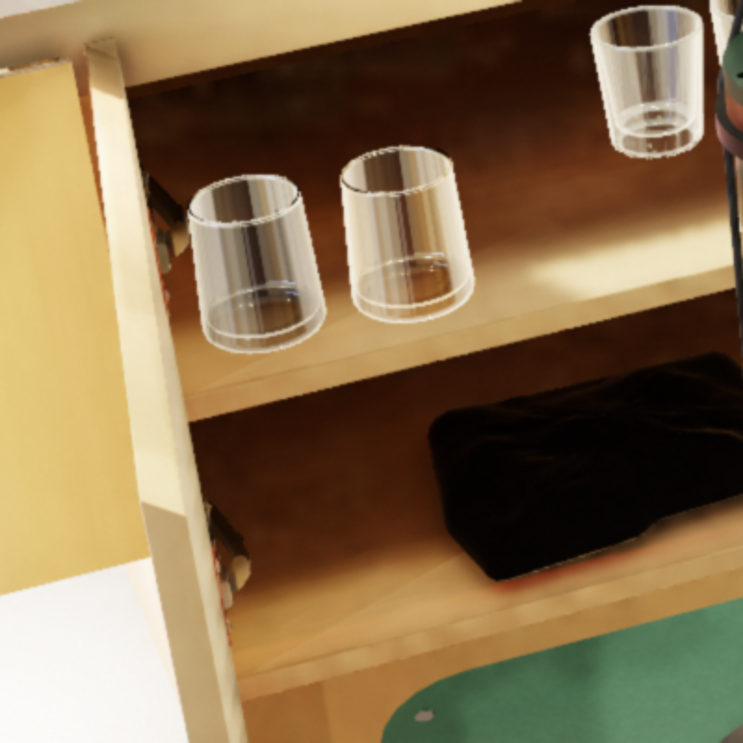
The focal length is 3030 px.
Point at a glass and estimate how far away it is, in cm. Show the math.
Pixel: (240, 251)
Opposite edges: (240, 176), (269, 350)
Apparent size = √((269 - 240)² + (350 - 176)²) = 176 px
Actual size ≈ 11.4 cm
Distance from the camera = focal length × actual size / apparent size = 3030 × 11.4 / 176 = 196.3 cm
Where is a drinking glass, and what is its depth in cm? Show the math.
Pixel: (411, 218)
Opposite edges: (398, 146), (416, 321)
Apparent size = √((416 - 398)² + (321 - 146)²) = 176 px
Actual size ≈ 11.4 cm
Distance from the camera = focal length × actual size / apparent size = 3030 × 11.4 / 176 = 196.3 cm
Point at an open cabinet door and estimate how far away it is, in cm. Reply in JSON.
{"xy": [169, 459], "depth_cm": 128.5}
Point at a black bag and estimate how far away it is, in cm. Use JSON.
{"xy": [558, 509], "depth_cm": 201.0}
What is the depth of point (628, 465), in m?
2.053
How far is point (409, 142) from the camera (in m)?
2.135
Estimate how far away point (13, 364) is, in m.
1.760
